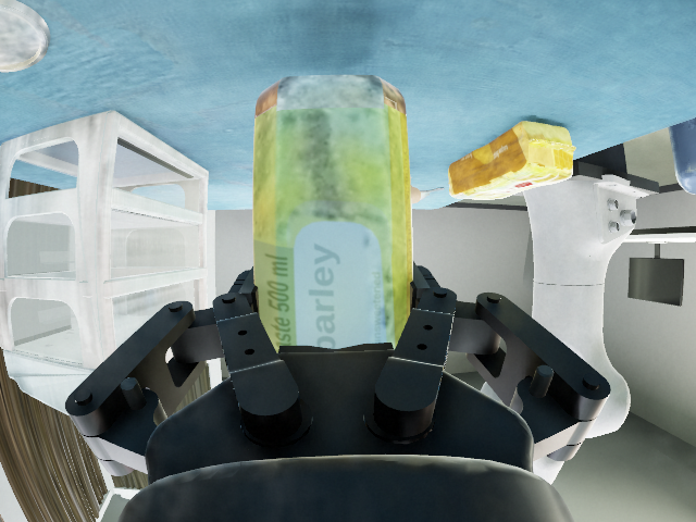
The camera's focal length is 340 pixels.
> From this vantage point, how far off is pixel column 283, row 364? Give it in cm. Just the number.
7
> From this vantage point, how far off is pixel column 448, row 82? Give it in cm. Just the number.
18
> From this vantage point, how far off is pixel column 336, row 432? Give it in cm. Just the number.
6
> From this vantage point, how far off is the yellow snack package at column 485, row 171? Give it in cm. Just the number.
30
> From this vantage point, how far off is pixel column 265, row 17? Give it in cm. Just the number.
12
> From this vantage point, how far off is pixel column 113, row 25? Give it in cm. Just the number.
10
> Give me the depth of pixel column 301, row 9. Give it in cm. Just the number.
12
